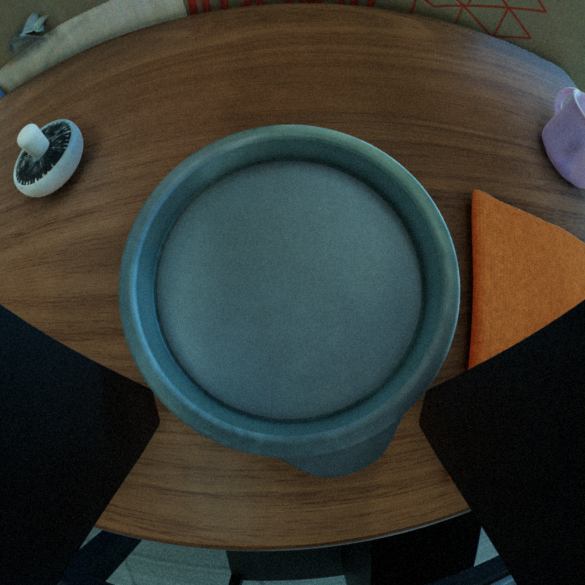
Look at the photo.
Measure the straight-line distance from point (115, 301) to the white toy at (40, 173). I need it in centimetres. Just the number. 7.8
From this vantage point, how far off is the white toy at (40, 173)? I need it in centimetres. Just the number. 9.6
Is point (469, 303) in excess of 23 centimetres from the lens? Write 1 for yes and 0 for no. 0
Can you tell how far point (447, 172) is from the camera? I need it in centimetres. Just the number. 11.6
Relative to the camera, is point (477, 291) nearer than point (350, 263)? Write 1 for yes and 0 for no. 0
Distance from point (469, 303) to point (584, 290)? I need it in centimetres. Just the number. 7.8
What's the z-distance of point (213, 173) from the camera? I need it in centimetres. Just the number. 6.0
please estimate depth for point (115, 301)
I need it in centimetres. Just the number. 10.3
